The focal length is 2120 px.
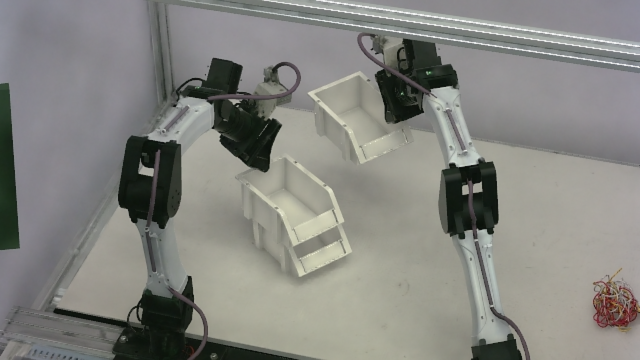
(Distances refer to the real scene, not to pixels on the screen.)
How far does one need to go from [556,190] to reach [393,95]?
0.471 m

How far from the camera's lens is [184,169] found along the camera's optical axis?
423.3 cm

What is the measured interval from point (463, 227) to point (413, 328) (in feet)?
1.025

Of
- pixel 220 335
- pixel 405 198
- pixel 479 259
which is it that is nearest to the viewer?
pixel 479 259

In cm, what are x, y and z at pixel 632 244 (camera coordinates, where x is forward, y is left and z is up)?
(401.0, -59.2, -12.2)

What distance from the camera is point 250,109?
3.888 metres

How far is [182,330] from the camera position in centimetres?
374.2

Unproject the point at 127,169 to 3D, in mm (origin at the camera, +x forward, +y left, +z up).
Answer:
(3554, 323, 18)

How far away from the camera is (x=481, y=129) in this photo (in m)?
4.322

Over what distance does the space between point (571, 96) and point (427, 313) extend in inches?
23.87

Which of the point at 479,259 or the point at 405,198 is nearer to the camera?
the point at 479,259

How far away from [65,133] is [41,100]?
154 millimetres

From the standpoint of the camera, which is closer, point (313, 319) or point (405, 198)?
point (313, 319)

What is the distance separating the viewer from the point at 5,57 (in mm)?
3710

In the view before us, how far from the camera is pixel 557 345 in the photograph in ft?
12.457

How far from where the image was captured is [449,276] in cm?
395.3

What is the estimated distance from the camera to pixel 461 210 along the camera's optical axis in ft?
11.768

